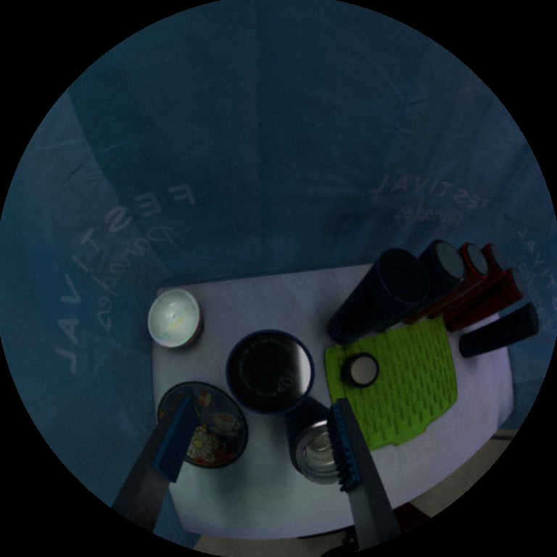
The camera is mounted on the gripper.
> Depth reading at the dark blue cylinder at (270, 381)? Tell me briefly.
Maybe 12.1 cm.
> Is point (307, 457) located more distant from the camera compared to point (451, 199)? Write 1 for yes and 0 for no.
0
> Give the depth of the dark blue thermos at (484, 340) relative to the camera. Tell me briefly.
It's 23.7 cm away.
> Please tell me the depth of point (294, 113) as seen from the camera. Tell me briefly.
Its depth is about 15.0 cm.
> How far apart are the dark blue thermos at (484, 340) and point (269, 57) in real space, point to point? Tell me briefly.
Estimated: 57.6 cm.
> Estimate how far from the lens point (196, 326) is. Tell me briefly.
Estimated at 29.9 cm.
